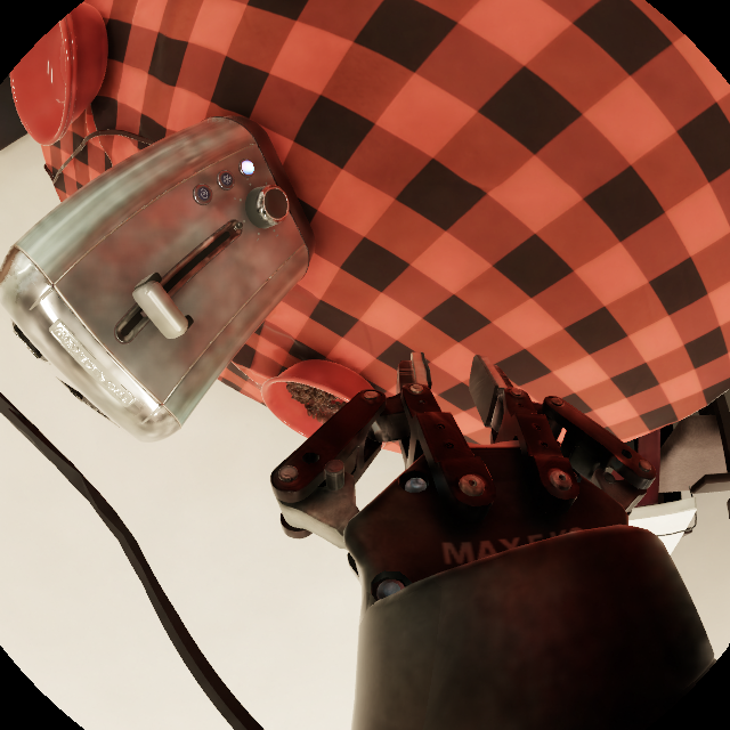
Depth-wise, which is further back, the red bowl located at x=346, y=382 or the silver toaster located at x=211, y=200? The red bowl
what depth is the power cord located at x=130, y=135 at About 17.8 cm
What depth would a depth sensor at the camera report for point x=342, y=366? About 34.4 cm
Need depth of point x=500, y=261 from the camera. About 19.7 cm
